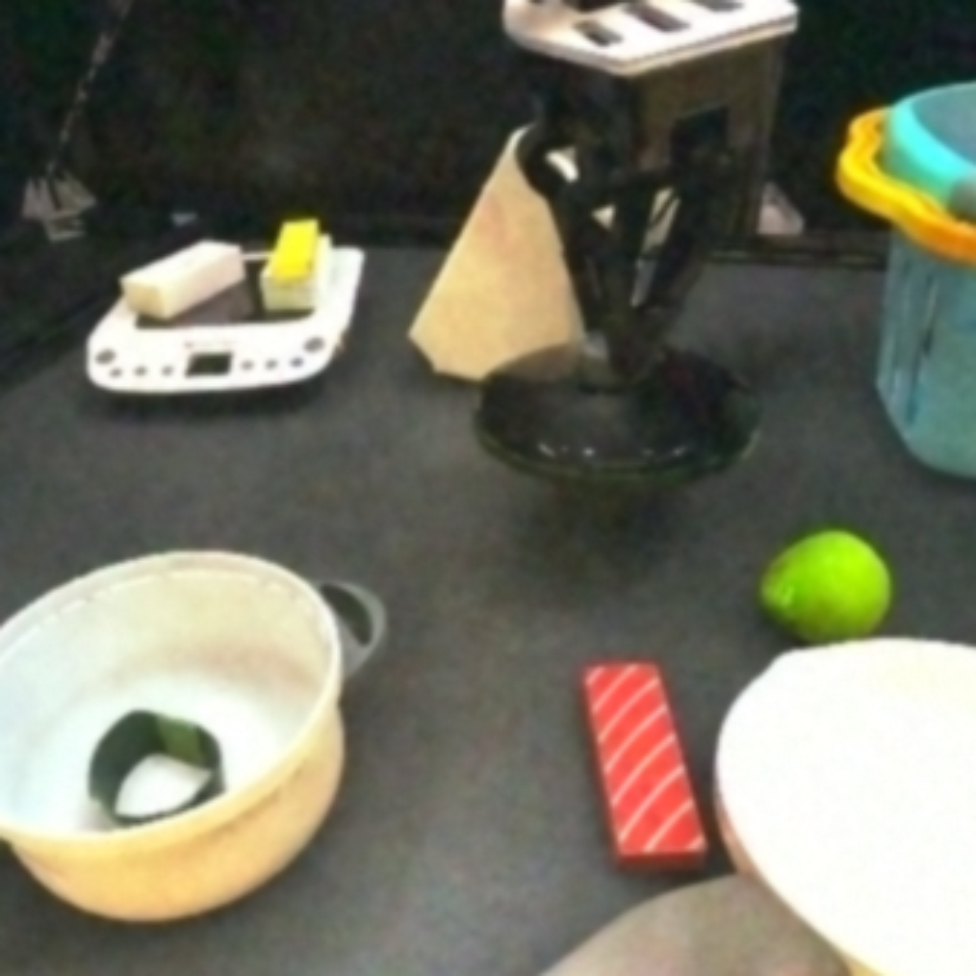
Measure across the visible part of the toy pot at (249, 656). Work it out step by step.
Real size ≈ 11.9 cm
Opposite edges: (70, 903), (190, 551)
Apparent size = √((190 - 70)² + (903 - 551)²) = 372 px
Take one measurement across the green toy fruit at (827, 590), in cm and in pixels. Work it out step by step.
Real size ≈ 3.8 cm
Opposite edges: (788, 630), (870, 548)
Apparent size = √((870 - 788)² + (630 - 548)²) = 116 px
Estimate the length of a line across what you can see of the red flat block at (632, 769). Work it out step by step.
Real size ≈ 2.7 cm
Opposite edges: (597, 776), (680, 760)
Apparent size = √((680 - 597)² + (776 - 760)²) = 85 px
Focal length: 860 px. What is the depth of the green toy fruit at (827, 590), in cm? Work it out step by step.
Depth = focal length · real size / apparent size = 860 · 3.8 / 116 = 28.2 cm
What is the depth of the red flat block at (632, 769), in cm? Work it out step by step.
Depth = focal length · real size / apparent size = 860 · 2.7 / 85 = 27.3 cm
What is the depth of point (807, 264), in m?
0.576
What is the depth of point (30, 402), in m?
0.530
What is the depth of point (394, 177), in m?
0.674
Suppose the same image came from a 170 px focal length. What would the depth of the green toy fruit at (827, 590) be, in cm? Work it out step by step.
Depth = focal length · real size / apparent size = 170 · 3.8 / 116 = 5.6 cm
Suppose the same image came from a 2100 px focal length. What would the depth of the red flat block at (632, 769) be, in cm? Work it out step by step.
Depth = focal length · real size / apparent size = 2100 · 2.7 / 85 = 66.7 cm
